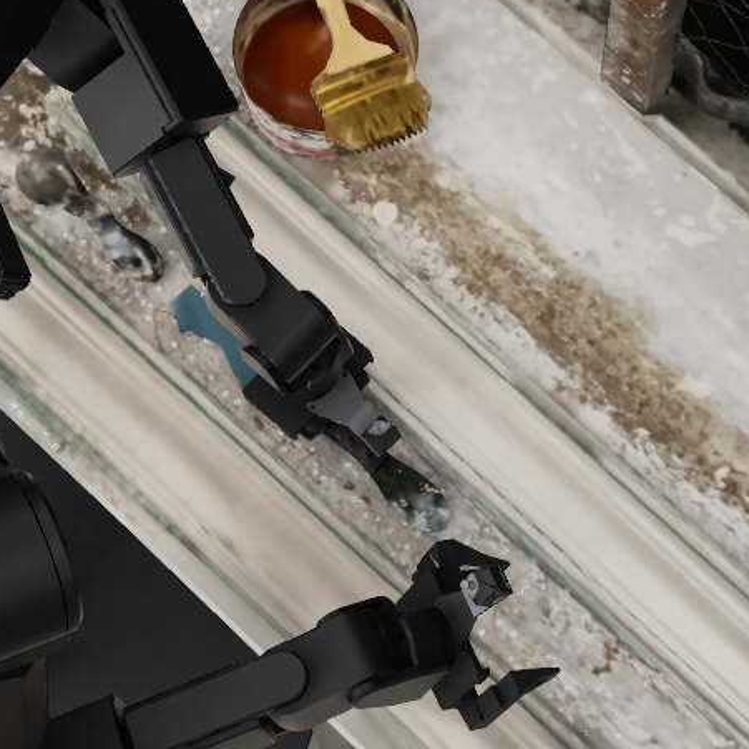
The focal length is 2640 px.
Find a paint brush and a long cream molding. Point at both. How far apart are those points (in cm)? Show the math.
Paint brush: pixel (352, 108), depth ~ 239.0 cm
Long cream molding: pixel (105, 392), depth ~ 237.0 cm
Offset in the image plane ~ 33.8 cm
Depth offset = 239.0 - 237.0 = 2.0 cm
Straight-line distance = sqrt(offset in the image plane**2 + depth offset**2) = sqrt(33.8**2 + 2.0**2) = 33.9 cm
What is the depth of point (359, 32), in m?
2.474
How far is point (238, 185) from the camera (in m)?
2.442
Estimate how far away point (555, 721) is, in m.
2.287
